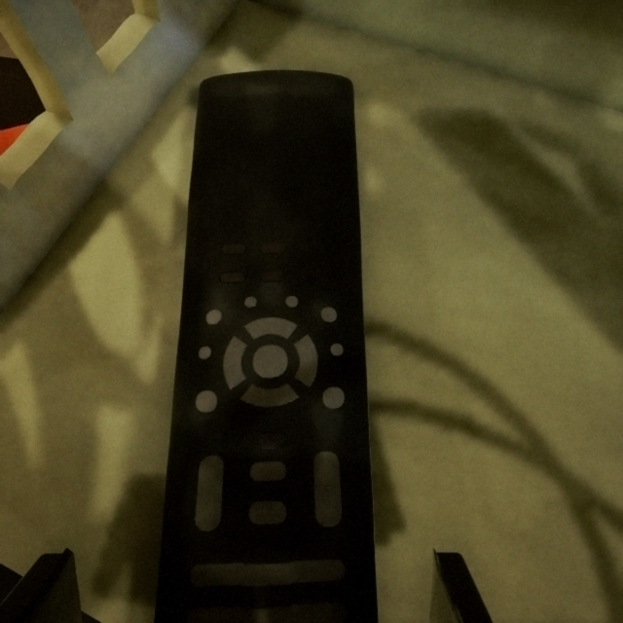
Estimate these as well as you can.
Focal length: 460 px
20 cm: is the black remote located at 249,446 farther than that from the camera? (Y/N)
N
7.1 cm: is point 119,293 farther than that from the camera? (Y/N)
Y
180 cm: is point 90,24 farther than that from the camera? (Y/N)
N
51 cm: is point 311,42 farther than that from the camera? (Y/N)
N
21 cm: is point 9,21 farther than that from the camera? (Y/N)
N
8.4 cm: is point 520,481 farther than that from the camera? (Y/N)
Y
